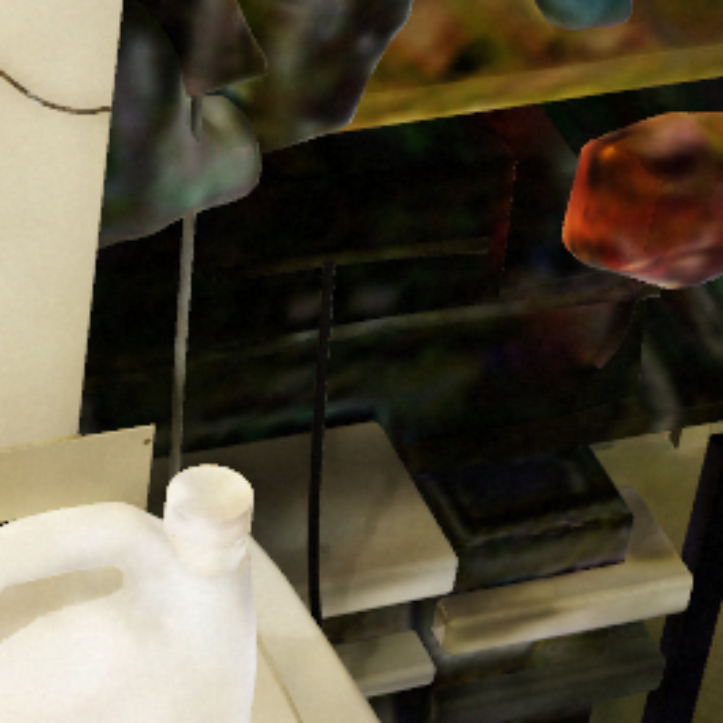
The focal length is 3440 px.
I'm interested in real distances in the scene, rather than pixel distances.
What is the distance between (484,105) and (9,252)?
22.85 inches

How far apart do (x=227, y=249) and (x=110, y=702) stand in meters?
0.94

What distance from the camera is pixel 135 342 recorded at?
236.1 cm

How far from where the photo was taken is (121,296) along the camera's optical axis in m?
2.33

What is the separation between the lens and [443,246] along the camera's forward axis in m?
2.40

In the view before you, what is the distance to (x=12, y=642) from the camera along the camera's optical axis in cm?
142.9

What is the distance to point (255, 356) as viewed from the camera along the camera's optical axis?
240.0cm

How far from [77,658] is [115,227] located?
0.69 meters

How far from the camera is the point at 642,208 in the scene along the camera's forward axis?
7.464ft

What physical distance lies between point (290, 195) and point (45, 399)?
19.48 inches

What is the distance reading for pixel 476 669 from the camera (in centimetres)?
258.1

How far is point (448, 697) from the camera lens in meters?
2.57

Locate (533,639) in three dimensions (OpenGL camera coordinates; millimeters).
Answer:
(127, -205, -2538)

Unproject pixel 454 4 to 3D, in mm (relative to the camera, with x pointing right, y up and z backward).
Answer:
(63, 244, -2346)

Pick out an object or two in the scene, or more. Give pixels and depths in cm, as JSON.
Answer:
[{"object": "red container", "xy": [650, 197], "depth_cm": 226.7}]
